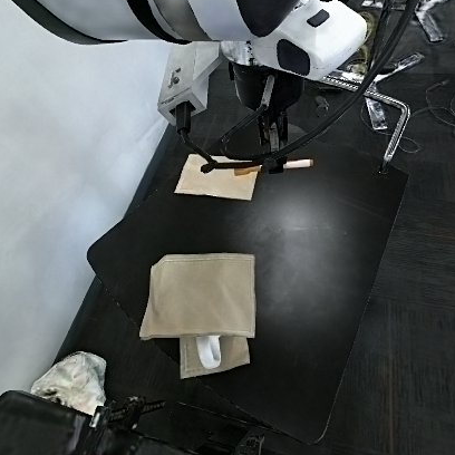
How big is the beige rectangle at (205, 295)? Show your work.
Real span ≈ 14.5 cm
Edges: (149, 297), (255, 295)
Apparent span = √((255 − 149)² + (297 − 295)²) = 106 px
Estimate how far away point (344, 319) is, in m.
0.437
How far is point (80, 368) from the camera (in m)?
1.253
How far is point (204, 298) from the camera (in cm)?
35.9
